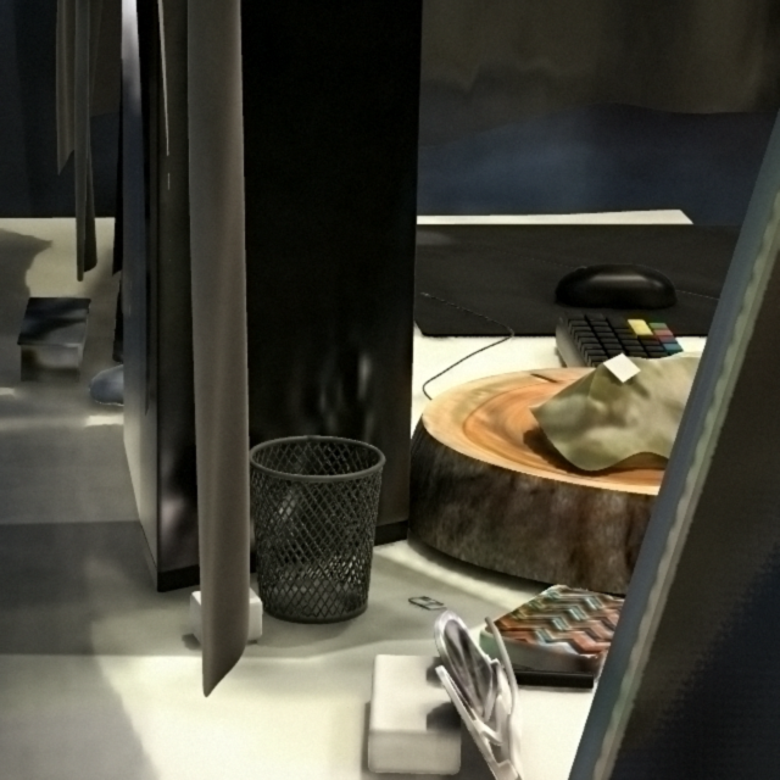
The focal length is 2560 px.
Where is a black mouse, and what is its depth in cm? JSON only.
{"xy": [616, 282], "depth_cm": 238.5}
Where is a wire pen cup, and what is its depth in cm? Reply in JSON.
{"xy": [334, 594], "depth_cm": 164.0}
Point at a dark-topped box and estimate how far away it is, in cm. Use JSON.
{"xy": [56, 327], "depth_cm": 215.2}
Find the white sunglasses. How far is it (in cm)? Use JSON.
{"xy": [461, 681], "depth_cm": 144.8}
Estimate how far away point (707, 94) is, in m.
2.785
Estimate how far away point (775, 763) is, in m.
0.835
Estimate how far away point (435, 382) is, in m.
2.149
